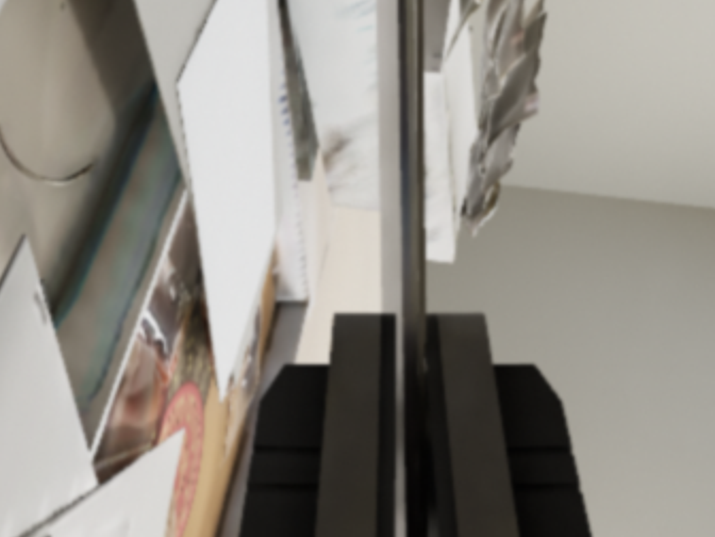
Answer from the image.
- Relative to the camera, is point (x=411, y=506) farther off than the white card at pixel (x=233, y=35)? (Y/N)
- N
- In this photo, does point (x=328, y=278) lie less than 60 cm from the point the shot was taken from? (Y/N)
- N
- Point (x=496, y=73) or point (x=452, y=523), farther from camera? Reply in plain English.
- That would be point (x=496, y=73).
- Compute the depth of point (x=420, y=369) in camera coordinates. Reply in plain English.
- I'd estimate 9.5 cm.
- Depth reading at point (x=262, y=180)? Reply in plain English.
- Looks like 52.2 cm.
- camera to point (x=377, y=527) distance pls
Reply in plain English.
- Close to 8.0 cm.
